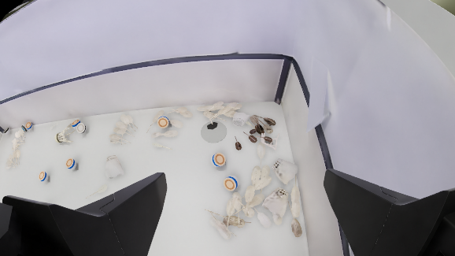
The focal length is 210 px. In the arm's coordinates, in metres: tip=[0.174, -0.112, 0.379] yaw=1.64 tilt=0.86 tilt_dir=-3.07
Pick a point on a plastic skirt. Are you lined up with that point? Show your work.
Plastic skirt: at (280, 199)
Spot straight below the gripper: (237, 235)
Offset right in the picture ≈ 0.078 m
Offset up in the picture ≈ 0.058 m
Picture right, in the arm's axes = (cos(yaw), sin(yaw)) = (cos(1.64), sin(1.64)) = (-0.069, 0.998)
Picture up, in the arm's axes = (-sin(yaw), cos(yaw)) = (-0.998, -0.069)
Move = offset right * picture right + offset up * picture up = 0.078 * (-0.069, 0.998) + 0.058 * (-0.998, -0.069) = (-0.063, 0.074) m
New position = tip + move = (0.174, -0.112) + (-0.063, 0.074) = (0.111, -0.038) m
Distance to move = sqrt((-0.063)^2 + 0.074^2) = 0.097 m
Lined up (within 0.02 m)? 0.097 >= 0.02, so no
